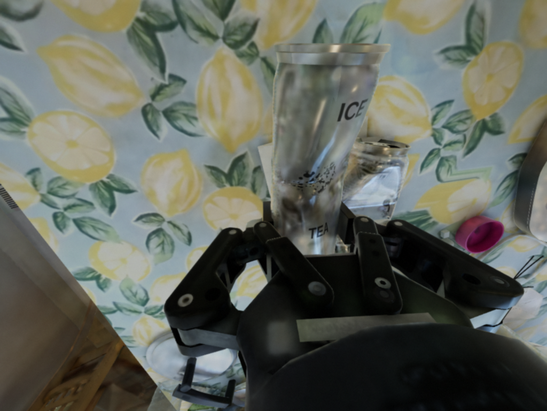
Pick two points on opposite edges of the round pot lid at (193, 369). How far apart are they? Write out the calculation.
True size ≈ 18.5 cm
Edge pixels: (145, 356), (236, 382)
Size in the image = sqrt((236 - 145)^2 + (382 - 356)^2) = 95 px
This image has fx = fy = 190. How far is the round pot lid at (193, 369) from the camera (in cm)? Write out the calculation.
Distance = focal length * true size / size in the image = 190 * 18.5 / 95 = 37.0 cm
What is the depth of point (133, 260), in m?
0.27
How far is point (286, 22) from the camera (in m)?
0.18
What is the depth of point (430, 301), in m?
0.07
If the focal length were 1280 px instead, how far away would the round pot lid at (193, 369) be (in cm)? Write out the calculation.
Distance = focal length * true size / size in the image = 1280 * 18.5 / 95 = 249.3 cm
